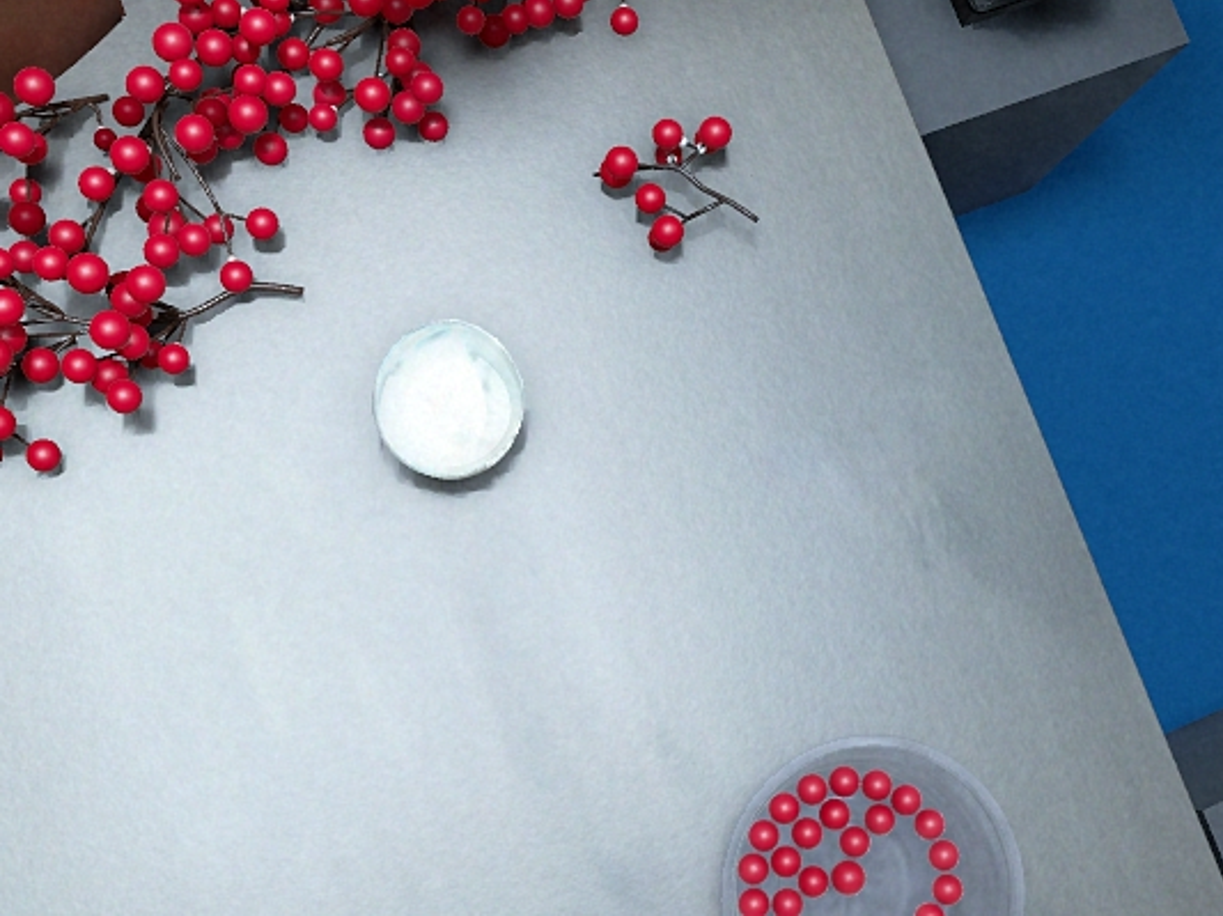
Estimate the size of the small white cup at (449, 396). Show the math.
Physical size ≈ 6.2 cm
Edge pixels: (424, 472), (474, 323)
Apparent size = sqrt((474 - 424)^2 + (472 - 323)^2) = 157 px
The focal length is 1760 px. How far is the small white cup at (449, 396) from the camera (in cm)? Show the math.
Depth = focal length * physical size / apparent size = 1760 * 6.2 / 157 = 69.5 cm
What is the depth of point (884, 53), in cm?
78.3
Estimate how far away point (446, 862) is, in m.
0.701
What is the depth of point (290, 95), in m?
0.694
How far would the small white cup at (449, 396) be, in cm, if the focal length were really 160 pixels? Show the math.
Depth = focal length * physical size / apparent size = 160 * 6.2 / 157 = 6.3 cm
